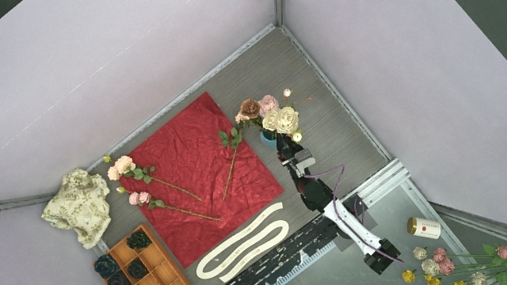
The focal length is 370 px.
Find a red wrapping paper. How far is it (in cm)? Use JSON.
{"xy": [192, 159], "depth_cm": 151.9}
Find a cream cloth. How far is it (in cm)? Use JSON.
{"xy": [83, 203], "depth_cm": 145.9}
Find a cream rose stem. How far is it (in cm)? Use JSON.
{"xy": [272, 118], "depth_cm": 96.0}
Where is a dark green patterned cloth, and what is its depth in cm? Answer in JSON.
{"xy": [143, 242], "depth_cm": 145.5}
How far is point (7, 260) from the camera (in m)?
1.17
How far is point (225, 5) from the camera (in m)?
1.12
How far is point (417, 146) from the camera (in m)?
1.16
